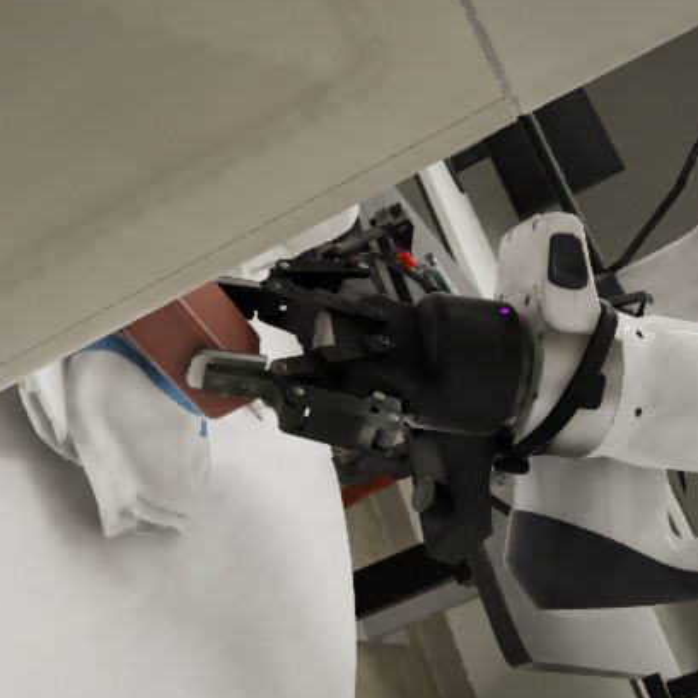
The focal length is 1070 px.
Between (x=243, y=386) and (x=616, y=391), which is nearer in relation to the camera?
(x=243, y=386)

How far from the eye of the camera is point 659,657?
1.745 meters

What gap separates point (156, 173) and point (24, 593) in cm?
26.3

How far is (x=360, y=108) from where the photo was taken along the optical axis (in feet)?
0.797

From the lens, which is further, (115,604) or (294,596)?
(294,596)

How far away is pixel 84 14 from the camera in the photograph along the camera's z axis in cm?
20.8

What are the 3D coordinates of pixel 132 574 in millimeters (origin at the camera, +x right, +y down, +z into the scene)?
(-109, 113, 533)

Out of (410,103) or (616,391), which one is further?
(616,391)

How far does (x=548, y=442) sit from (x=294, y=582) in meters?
0.233

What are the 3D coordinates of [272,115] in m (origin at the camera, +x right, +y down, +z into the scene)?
(-0.017, -0.053, 0.241)

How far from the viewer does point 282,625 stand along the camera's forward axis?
26.38 inches

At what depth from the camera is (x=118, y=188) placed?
0.814 ft

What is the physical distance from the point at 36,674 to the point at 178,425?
0.634 feet

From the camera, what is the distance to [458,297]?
567mm

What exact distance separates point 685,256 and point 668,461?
0.482 metres

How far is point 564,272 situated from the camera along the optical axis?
56.8 cm

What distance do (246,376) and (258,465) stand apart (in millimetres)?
247

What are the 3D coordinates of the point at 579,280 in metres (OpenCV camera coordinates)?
(0.122, -0.036, 0.567)

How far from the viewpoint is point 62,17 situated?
0.681 feet

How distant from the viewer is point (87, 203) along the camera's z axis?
0.250 meters

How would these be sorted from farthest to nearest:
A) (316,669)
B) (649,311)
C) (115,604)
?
(649,311) → (316,669) → (115,604)

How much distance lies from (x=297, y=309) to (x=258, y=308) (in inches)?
0.89

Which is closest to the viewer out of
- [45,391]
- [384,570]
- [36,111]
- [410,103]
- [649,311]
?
[36,111]
